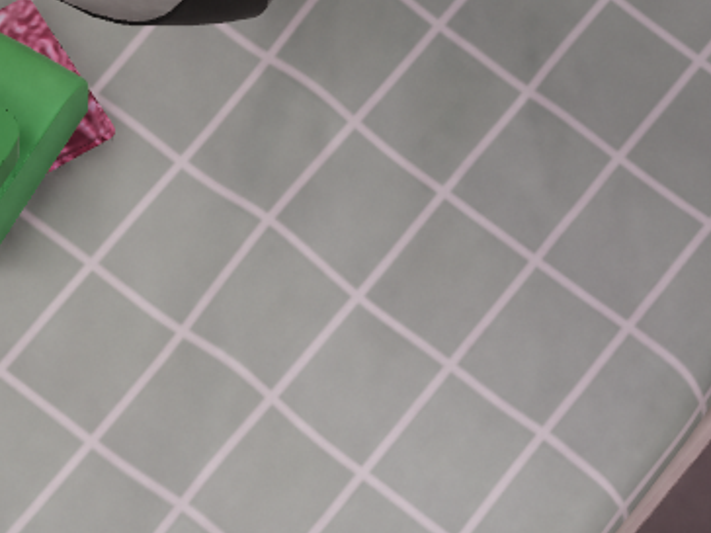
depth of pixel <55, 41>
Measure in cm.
117.7 cm from the camera.

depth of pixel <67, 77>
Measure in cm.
113.9 cm from the camera.

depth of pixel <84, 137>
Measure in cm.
116.5 cm from the camera.

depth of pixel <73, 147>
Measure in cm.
116.4 cm from the camera.

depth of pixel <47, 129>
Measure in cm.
112.8 cm from the camera.

